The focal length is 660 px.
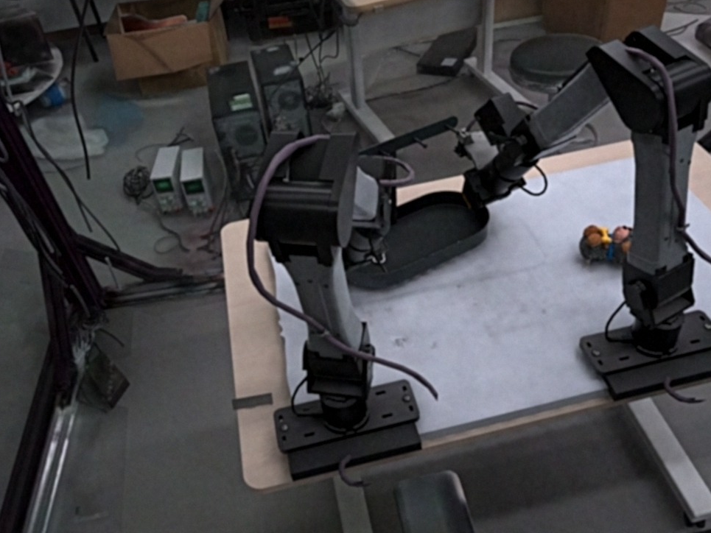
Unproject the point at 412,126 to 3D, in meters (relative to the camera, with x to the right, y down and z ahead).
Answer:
(0.232, -0.573, 2.711)

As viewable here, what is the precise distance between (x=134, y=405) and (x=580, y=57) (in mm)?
1657

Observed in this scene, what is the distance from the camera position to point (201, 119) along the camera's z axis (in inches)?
115.21

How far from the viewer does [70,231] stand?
76.38 inches

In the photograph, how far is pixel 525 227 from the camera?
1208 mm

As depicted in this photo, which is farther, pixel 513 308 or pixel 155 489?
pixel 155 489

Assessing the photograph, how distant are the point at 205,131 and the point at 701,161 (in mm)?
2054

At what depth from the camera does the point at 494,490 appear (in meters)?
1.512

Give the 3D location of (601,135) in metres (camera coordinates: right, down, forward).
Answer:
(0.940, -0.503, 2.528)

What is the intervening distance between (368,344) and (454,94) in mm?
2212

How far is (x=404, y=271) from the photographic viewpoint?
110.9 cm

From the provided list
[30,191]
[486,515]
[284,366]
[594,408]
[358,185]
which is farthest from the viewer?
[30,191]

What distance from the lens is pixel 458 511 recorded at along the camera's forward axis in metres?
0.794

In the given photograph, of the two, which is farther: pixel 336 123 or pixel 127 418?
pixel 336 123

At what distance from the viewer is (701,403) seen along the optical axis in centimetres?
162.3

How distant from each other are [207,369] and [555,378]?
116.1 cm

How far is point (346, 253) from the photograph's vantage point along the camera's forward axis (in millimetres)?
1028
